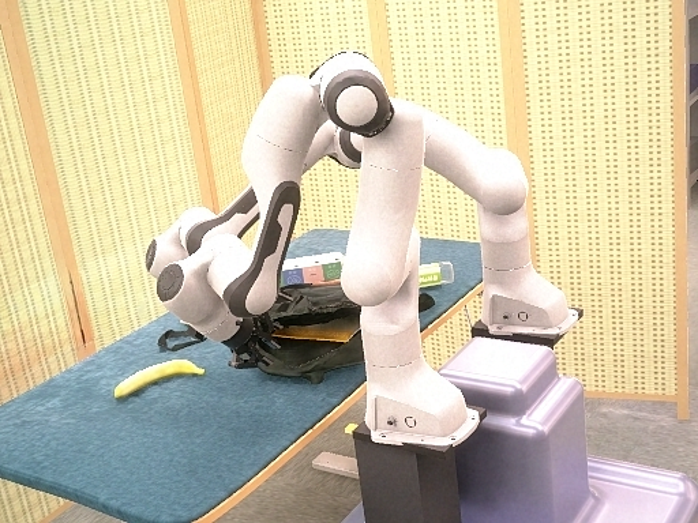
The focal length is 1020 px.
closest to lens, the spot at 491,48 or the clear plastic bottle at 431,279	clear plastic bottle at 431,279
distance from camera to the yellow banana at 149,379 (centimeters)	229
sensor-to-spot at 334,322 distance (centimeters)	246
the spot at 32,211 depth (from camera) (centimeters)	290
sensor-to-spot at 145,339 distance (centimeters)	255
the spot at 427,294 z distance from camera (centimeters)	254
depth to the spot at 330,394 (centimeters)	215
